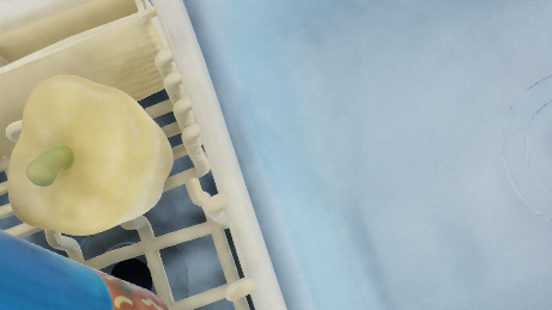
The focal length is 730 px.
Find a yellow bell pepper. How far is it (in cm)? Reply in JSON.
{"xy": [98, 147], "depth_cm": 20.5}
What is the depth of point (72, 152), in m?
0.208
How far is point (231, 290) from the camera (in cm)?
21.3
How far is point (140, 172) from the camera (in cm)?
21.2
